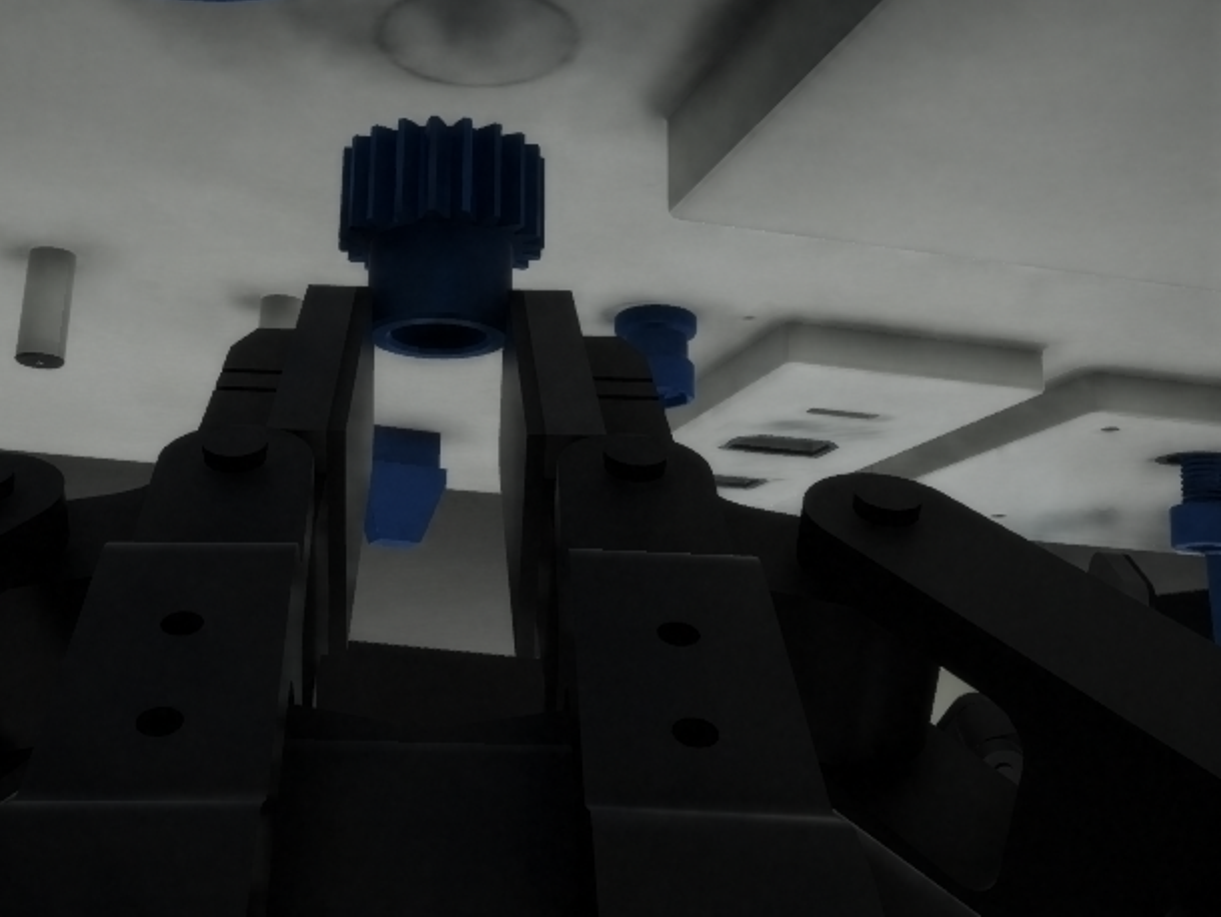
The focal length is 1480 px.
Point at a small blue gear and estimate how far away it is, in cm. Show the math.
Location: (421, 245)
Edge pixels: (441, 118), (441, 358)
Size in the image = 358 - 118 = 240 px
Actual size: about 2.6 cm
Distance from the camera = focal length * actual size / size in the image = 1480 * 2.6 / 240 = 16.0 cm
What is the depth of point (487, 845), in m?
0.08
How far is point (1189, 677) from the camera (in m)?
0.09
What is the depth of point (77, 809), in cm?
6.7
